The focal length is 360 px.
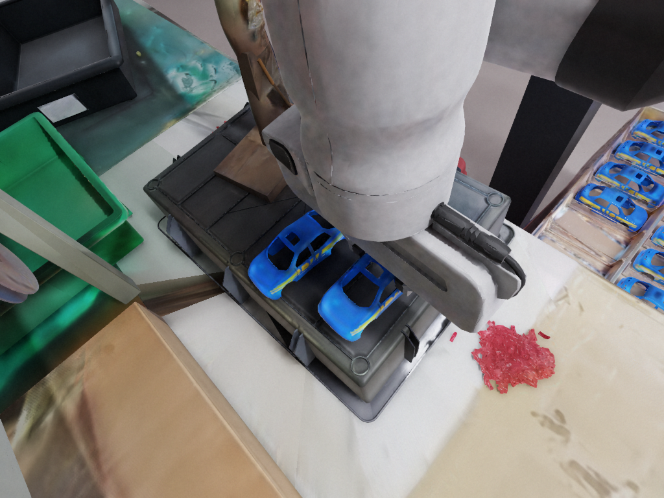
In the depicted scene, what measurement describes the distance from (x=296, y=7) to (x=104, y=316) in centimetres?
55.0

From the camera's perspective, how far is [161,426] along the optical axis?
0.377 metres

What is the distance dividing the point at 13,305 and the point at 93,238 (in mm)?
124

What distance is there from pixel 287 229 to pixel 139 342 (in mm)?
223

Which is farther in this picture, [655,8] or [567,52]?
[567,52]

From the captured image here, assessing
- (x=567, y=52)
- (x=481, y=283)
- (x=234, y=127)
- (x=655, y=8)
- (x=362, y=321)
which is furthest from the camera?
(x=234, y=127)

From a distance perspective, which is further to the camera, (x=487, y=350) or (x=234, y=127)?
(x=234, y=127)

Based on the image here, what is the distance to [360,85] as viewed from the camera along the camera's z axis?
0.126 meters

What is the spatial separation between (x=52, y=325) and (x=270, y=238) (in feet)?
1.202

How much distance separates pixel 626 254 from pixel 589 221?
10.1 cm

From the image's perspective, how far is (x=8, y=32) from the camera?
91.5 centimetres

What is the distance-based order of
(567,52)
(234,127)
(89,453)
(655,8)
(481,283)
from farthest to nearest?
(234,127) > (89,453) > (481,283) > (567,52) > (655,8)

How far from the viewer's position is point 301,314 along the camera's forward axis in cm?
38.4

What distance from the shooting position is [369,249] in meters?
0.284

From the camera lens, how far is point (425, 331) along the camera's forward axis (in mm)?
442

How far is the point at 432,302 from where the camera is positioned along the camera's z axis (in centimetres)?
26.0

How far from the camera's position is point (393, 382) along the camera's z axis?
0.424 metres

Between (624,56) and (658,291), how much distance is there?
678 mm

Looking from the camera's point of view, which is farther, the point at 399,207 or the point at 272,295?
the point at 272,295

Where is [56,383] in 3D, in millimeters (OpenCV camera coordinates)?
(-315, 154, 414)

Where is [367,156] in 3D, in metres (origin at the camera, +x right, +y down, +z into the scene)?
(0.016, -0.041, 0.161)

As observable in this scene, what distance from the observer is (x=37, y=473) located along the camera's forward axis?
14.58 inches

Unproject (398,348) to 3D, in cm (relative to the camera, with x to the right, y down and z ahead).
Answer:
(6.8, 10.2, 37.1)
